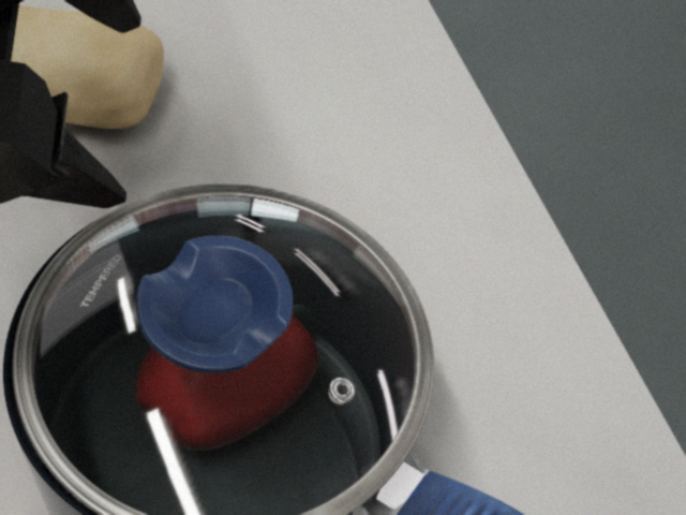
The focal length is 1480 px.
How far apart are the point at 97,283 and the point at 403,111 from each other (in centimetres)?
24.8

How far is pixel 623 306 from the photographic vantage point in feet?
5.371

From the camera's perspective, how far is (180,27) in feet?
2.692

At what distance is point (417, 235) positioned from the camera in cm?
75.3

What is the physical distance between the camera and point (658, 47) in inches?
73.10

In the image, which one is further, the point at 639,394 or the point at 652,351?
the point at 652,351

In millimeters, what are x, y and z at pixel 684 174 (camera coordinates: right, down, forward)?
(403, -98, 1747)

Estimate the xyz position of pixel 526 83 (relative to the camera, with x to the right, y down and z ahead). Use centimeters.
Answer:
(22.5, -21.3, 180.9)

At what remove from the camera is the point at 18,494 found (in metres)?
0.660

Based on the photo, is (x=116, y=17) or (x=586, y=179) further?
(x=586, y=179)

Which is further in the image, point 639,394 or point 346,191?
point 346,191

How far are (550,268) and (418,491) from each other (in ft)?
0.627

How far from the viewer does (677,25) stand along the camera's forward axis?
6.170 ft

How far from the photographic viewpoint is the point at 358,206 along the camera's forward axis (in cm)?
76.1

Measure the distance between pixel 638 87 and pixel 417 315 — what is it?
1.266 m

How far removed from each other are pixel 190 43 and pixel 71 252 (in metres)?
0.225

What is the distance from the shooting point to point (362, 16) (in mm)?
834
